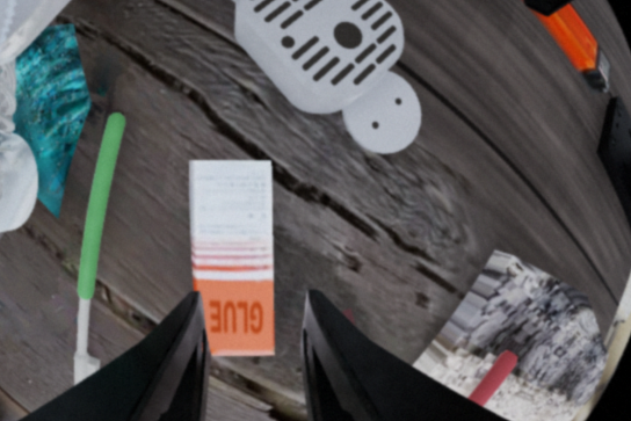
**Question:** If the end effector travels 7 centimetres straight along where it's pointed, does it stop short of the orange lighter located at (581, 55)?
**Answer:** No

**Question:** If the end effector travels 20 centimetres straight along where it's pointed, does it stop short of the white vented cover located at (301, 19)?
**Answer:** No

**Question:** If the end effector travels 5 centimetres straight along where it's pointed, does it stop short of pixel (347, 69)?
**Answer:** Yes

